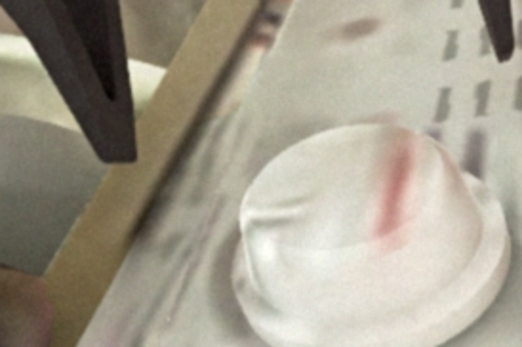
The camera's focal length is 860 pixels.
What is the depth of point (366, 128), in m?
0.222
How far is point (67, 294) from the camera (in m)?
0.235
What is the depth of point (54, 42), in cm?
18.6
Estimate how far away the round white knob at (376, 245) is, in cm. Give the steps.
Actual span ~ 6.6 cm
Opposite edges: (236, 245), (510, 245)
Span in the image = 510 - 236 = 274 px
Depth = focal length * actual span / span in the image = 860 * 6.6 / 274 = 20.7 cm
